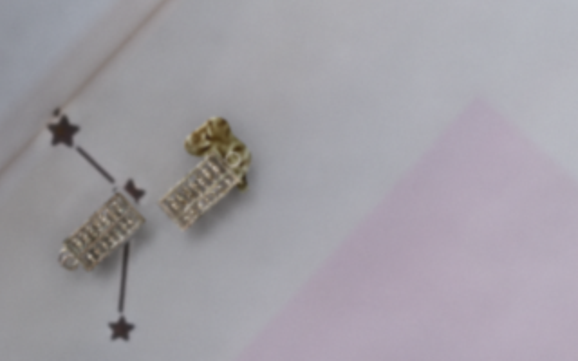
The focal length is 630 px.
the small charm at 214,132 distance to camera:
12.2 cm
the spot at 304,242 distance to camera:
12.6 cm
the spot at 199,33 distance to camera:
12.3 cm
the rectangular grid charm at 91,219 distance to camera:
12.3 cm
the spot at 546,125 distance to camera:
12.3 cm
the spot at 441,165 distance to camera:
12.4 cm
depth of the spot at 277,8:
12.2 cm
